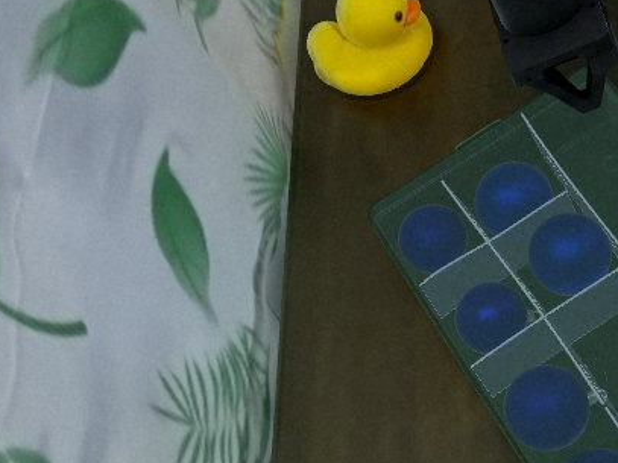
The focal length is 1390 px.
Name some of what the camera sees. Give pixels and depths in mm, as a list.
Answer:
- yellow rubber duck (374, 50): 1079 mm

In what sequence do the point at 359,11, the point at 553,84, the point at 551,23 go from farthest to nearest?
the point at 359,11 > the point at 553,84 > the point at 551,23

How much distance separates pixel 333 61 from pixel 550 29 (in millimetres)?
275

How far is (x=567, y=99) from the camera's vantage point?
3.026 feet

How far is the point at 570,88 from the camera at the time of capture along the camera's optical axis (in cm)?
92.0

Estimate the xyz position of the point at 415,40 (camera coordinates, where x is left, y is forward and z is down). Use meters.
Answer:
(-0.083, 1.084, -0.149)

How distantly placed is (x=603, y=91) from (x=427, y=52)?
20.9cm

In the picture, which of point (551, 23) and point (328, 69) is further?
point (328, 69)

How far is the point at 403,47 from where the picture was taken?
1078 mm

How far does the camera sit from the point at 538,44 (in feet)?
2.787

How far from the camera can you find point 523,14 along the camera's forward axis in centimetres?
84.3

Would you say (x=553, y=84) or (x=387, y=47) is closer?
(x=553, y=84)

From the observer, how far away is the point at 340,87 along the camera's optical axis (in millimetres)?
1099

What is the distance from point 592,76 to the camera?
2.970 ft

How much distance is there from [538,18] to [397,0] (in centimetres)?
23.5

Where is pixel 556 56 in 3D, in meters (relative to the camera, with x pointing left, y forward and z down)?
(-0.150, 0.836, -0.106)

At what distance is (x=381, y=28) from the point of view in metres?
1.058

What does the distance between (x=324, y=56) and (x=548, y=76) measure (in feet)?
0.790
